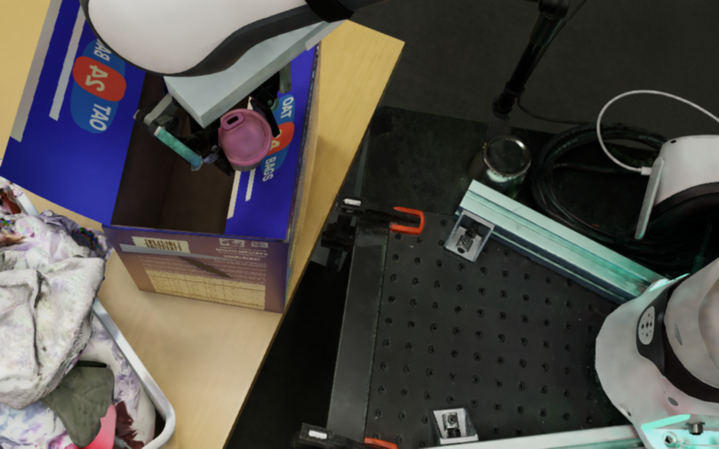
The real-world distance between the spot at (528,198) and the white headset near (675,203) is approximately 0.168 m.
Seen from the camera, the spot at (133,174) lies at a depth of 0.780 m.
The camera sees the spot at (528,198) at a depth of 1.015 m.
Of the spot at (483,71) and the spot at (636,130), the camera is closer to the spot at (636,130).
